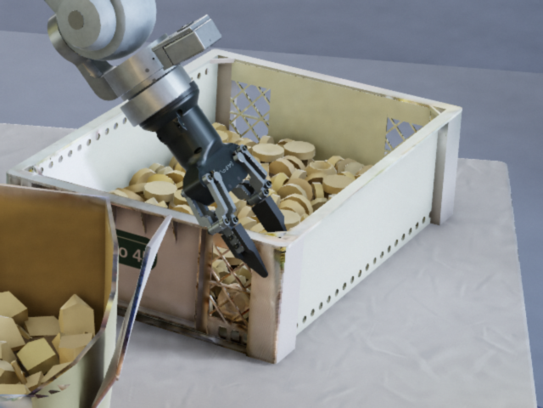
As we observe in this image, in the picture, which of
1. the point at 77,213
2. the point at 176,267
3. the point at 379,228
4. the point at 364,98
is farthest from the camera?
the point at 364,98

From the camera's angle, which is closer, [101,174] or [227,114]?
[101,174]

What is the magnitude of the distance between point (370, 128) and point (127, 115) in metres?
0.482

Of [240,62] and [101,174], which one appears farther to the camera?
[240,62]

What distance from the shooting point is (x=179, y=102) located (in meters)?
2.109

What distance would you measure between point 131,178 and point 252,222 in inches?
7.40

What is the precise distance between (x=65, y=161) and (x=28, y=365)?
0.389m

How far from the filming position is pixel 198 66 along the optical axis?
2.556 metres

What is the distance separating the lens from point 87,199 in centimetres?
205.3

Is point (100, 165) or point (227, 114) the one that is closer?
point (100, 165)

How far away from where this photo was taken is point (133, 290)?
224.2 cm

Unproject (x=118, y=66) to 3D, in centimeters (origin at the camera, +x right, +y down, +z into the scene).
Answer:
(-14.9, -13.4, 210.2)

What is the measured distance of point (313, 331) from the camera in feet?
7.366

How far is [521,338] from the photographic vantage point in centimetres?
225.7

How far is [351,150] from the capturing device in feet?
8.378

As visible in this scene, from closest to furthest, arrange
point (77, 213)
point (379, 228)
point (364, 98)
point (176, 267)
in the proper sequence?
point (77, 213), point (176, 267), point (379, 228), point (364, 98)

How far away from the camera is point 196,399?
2.098 meters

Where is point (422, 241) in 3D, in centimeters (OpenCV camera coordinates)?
(17.3, 4.3, 246.2)

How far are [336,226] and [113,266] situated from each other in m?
0.395

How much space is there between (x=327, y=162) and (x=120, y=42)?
18.99 inches

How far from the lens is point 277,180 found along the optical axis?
2.487m

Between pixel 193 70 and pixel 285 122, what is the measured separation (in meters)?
0.129

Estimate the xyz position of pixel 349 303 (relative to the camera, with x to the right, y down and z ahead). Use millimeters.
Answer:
(83, 106, 2309)
